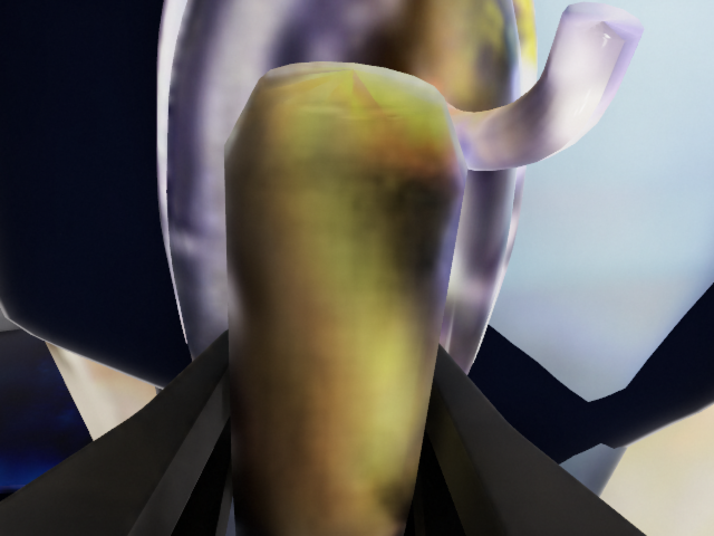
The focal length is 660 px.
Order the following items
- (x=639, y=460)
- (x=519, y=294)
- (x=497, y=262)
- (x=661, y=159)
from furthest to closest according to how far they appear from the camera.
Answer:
(x=639, y=460), (x=519, y=294), (x=661, y=159), (x=497, y=262)

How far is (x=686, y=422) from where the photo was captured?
0.437 meters

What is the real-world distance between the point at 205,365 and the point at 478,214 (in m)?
0.085

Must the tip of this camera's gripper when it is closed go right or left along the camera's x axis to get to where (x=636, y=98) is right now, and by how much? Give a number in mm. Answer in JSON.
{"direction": "right", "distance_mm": 92}

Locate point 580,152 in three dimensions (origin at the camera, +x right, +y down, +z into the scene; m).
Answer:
(0.074, -0.038, 0.217)

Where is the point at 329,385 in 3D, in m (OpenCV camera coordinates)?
(-0.003, 0.014, 0.076)

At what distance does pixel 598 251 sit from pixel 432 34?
0.133 metres

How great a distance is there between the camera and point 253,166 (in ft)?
0.218

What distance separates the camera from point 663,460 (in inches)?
18.11

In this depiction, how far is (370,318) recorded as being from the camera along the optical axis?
72mm

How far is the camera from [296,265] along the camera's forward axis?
68mm

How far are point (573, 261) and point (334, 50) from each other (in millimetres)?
141

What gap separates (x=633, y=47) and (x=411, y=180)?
0.036 m

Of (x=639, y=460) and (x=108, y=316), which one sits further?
(x=639, y=460)

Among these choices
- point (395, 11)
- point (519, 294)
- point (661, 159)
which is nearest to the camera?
point (395, 11)

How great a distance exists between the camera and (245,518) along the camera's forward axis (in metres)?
0.099

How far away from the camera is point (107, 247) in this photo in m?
0.241

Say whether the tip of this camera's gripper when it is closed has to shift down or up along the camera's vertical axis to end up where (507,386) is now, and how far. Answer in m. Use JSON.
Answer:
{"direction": "down", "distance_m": 0.033}

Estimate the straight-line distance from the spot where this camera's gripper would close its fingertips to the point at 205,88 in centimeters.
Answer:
6.6

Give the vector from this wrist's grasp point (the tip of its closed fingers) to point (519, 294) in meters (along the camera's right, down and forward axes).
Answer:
(0.066, -0.006, 0.132)

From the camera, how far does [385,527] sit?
0.318 ft

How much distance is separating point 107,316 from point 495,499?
224 mm

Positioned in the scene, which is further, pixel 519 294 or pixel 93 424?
pixel 93 424

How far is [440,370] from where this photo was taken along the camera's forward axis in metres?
0.099

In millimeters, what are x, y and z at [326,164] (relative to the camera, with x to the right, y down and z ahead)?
(-3, -10, 63)

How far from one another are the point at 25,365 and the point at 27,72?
1.229 m

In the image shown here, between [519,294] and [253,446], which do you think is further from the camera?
[519,294]
